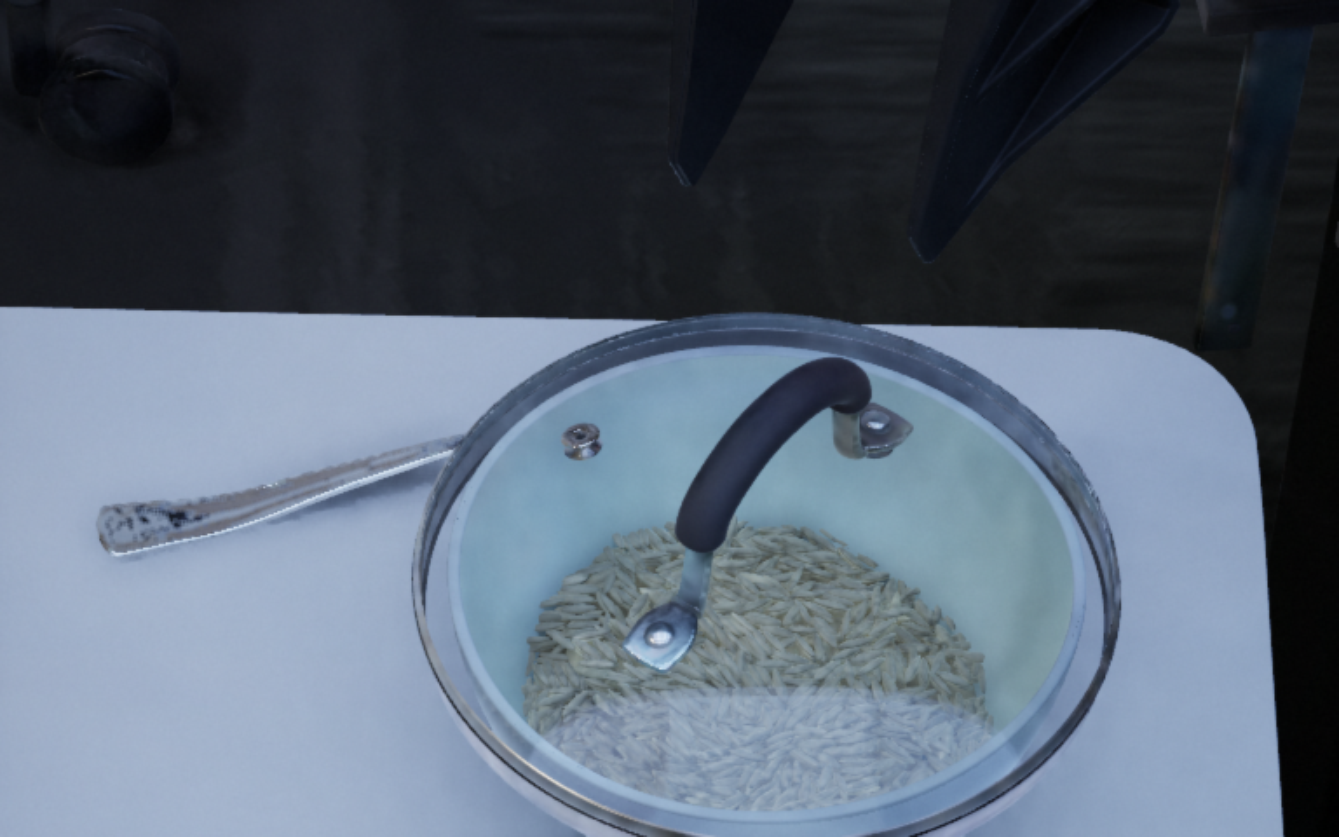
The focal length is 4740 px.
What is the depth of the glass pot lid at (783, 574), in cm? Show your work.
Physical size ~ 16.7 cm
Opposite edges: (411, 574), (1118, 574)
Apparent size = 1118 - 411 = 707 px
Depth = focal length * physical size / apparent size = 4740 * 16.7 / 707 = 112.0 cm
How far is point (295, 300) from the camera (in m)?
2.152
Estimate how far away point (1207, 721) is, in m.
1.193
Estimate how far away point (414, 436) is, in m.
1.253
